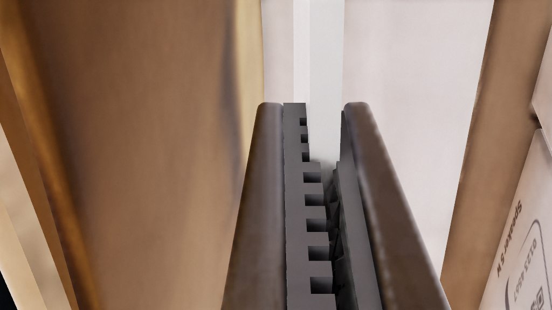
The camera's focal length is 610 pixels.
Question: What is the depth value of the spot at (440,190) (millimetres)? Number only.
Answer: 273

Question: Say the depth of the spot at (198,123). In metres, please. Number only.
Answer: 0.176

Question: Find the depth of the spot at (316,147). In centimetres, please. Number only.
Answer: 6.9

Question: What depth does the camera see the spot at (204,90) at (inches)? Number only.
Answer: 7.0

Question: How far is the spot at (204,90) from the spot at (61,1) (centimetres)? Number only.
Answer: 8.3

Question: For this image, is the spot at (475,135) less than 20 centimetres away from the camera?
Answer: no

